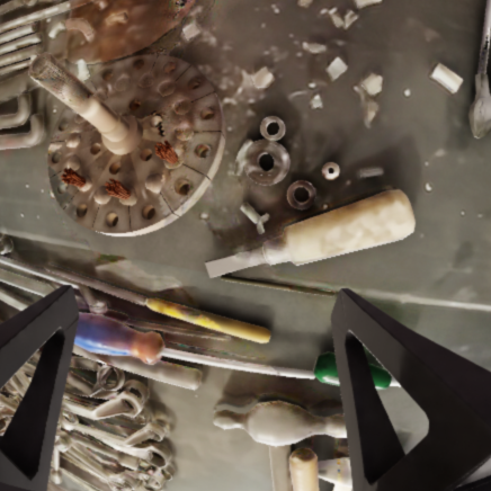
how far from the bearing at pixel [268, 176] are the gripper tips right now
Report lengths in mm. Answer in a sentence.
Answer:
The bearing at pixel [268, 176] is located 136 mm from the end effector's fingertips.
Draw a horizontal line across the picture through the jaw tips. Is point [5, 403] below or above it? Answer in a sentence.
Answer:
Point [5, 403] appears below the jaw tips in the picture.
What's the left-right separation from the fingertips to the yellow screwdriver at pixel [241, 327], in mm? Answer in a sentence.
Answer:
Taken left-right from the claw, the yellow screwdriver at pixel [241, 327] is located 23 mm to the right.
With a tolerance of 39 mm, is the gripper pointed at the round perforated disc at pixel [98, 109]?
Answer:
No.
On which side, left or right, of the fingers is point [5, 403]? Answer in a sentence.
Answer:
Horizontally, point [5, 403] is offset from the gripper to the left.
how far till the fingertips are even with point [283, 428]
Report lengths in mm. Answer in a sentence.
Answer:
In the gripper's forward direction, the gap from the tips to point [283, 428] measures 39 mm.
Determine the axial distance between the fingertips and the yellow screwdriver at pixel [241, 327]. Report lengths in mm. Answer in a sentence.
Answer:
To be level with the yellow screwdriver at pixel [241, 327], the gripper must still advance 97 mm.
